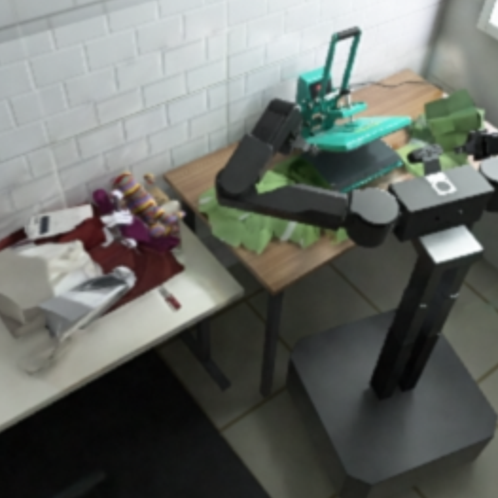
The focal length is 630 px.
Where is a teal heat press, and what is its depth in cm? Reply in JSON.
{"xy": [345, 167], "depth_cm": 213.5}
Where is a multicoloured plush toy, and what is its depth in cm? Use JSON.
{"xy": [127, 184], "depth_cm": 199.7}
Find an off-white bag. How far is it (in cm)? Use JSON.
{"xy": [6, 273], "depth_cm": 177.5}
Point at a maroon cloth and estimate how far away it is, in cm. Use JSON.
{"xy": [160, 266], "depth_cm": 194.9}
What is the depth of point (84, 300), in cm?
174.4
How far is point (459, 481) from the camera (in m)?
2.314
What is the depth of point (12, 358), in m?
1.758
